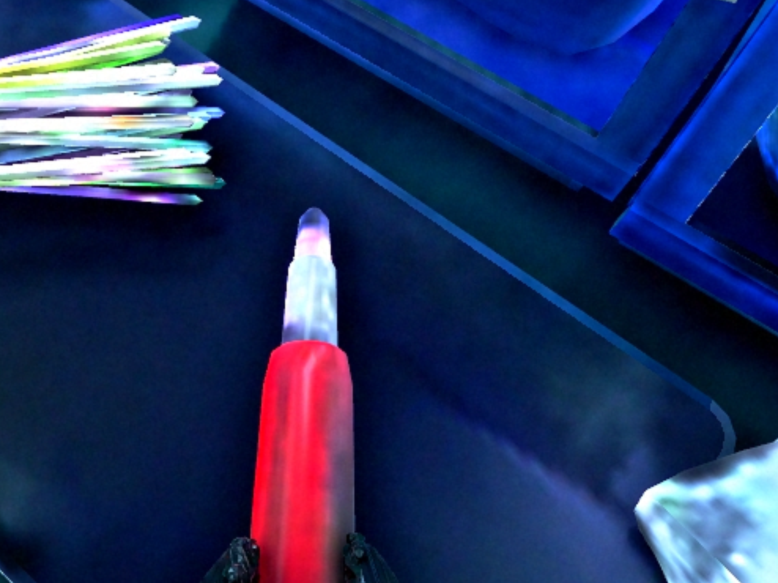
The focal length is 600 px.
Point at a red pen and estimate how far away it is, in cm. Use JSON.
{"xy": [292, 550], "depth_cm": 8.6}
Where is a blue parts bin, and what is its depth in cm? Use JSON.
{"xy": [703, 183], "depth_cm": 10.5}
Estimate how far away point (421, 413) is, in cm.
11.0
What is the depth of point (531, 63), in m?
0.16
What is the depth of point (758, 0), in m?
0.10
